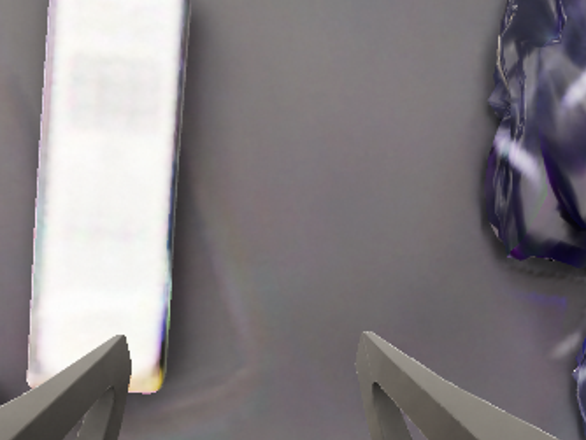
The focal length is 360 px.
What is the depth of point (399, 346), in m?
0.19
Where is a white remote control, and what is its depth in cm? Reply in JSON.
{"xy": [132, 123], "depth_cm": 14.6}
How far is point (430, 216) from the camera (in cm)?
18.6
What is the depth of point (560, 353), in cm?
20.3
